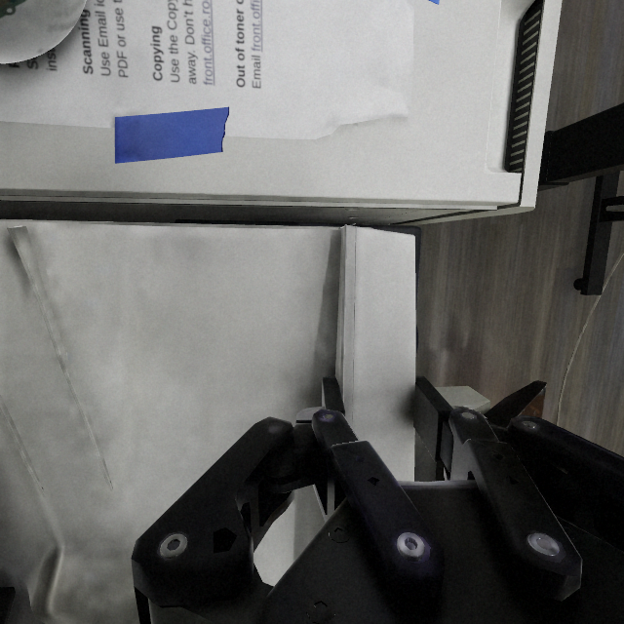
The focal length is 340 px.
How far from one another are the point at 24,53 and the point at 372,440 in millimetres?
242

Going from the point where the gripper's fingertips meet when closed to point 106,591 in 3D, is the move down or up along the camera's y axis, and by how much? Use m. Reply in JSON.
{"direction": "down", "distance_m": 0.102}

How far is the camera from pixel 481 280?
51.47 inches

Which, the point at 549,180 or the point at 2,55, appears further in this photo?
the point at 549,180

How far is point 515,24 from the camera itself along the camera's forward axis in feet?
0.73

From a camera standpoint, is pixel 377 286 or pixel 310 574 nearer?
pixel 310 574

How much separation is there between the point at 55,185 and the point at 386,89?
0.645 feet

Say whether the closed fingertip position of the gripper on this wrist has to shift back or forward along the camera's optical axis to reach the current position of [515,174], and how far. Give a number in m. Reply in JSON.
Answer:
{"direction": "forward", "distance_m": 0.056}

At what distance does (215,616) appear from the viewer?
0.06 meters

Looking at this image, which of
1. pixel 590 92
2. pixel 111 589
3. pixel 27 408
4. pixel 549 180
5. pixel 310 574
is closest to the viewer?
pixel 310 574

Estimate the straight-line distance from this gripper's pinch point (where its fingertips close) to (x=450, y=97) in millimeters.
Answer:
185

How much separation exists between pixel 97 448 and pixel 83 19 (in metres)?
0.21

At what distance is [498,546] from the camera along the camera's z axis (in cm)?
7.2

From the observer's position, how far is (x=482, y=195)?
22.3 cm

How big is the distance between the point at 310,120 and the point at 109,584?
0.897 ft

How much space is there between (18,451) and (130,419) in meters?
0.05

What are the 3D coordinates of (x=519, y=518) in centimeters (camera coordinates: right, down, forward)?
(4.3, 4.3, 7.1)

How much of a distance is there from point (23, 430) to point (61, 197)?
140 millimetres

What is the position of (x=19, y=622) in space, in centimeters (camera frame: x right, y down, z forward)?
(-16.4, 17.4, 18.9)

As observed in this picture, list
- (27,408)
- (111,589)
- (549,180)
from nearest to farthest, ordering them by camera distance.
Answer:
(27,408) → (111,589) → (549,180)

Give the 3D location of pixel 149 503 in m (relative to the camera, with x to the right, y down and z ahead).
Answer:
(-0.084, 0.100, 0.176)

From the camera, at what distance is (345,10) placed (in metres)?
0.19

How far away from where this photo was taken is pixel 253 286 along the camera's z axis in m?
0.15

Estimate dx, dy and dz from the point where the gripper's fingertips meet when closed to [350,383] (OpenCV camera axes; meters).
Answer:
(-0.013, -0.009, -0.019)

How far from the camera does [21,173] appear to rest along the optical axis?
0.18 meters

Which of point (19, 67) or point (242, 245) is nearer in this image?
point (242, 245)

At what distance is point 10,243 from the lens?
11.3 centimetres
